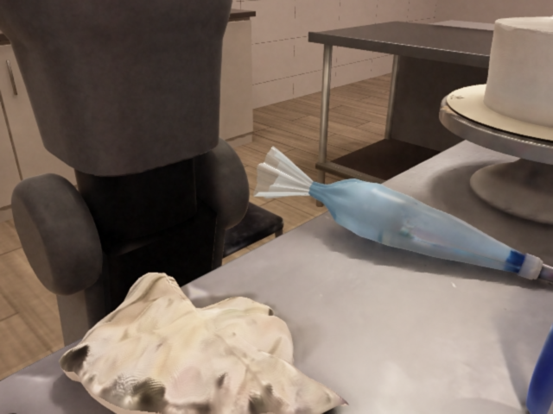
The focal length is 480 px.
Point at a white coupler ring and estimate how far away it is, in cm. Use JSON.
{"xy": [530, 262], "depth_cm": 47.2}
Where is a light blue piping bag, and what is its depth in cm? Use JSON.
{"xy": [368, 202], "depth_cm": 51.6}
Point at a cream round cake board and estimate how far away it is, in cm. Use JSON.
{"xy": [466, 99], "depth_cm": 64.1}
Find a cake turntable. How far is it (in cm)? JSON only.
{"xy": [534, 175], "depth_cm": 61.9}
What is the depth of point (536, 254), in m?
0.528
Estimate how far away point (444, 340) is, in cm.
40.7
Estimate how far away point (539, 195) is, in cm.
60.3
